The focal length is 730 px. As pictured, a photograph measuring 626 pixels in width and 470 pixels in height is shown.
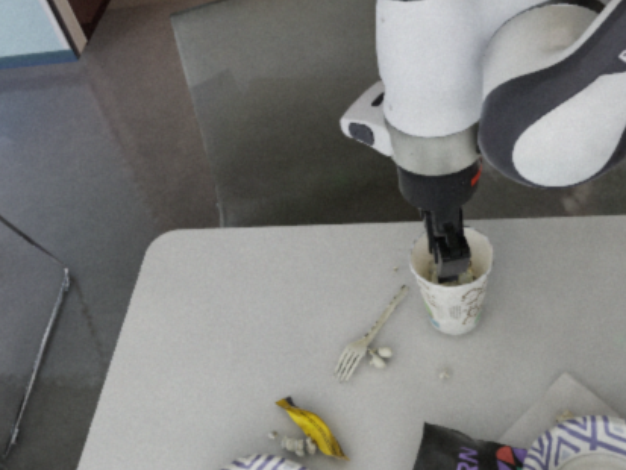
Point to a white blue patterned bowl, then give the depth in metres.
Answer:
(587,461), 0.757 metres

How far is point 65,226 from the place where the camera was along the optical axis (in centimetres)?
218.1

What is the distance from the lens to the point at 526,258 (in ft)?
3.050

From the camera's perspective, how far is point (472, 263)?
2.825 feet

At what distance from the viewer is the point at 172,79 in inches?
101.42

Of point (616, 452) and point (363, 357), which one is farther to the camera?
point (363, 357)

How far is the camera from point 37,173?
2372 millimetres

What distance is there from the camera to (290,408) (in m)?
0.830

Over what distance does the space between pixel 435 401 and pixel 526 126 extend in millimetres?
415

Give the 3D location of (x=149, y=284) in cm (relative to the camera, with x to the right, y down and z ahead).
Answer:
(-23.1, 6.9, 100.5)

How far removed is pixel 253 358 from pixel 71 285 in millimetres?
1279

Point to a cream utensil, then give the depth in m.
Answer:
(358, 347), 0.869 m

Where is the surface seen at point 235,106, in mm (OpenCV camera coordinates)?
(-152, -251, 1412)

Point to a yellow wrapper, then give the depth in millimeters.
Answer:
(314, 429), 815 millimeters

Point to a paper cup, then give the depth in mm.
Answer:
[466,303], 817 mm

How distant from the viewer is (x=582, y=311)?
87.0 centimetres

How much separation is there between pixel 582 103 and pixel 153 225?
69.24 inches

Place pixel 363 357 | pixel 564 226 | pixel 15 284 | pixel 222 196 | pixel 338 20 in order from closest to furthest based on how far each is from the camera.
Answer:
pixel 363 357 < pixel 564 226 < pixel 338 20 < pixel 222 196 < pixel 15 284

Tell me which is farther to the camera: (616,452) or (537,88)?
(616,452)

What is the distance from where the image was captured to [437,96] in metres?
0.587

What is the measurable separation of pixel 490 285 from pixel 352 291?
16.6 cm
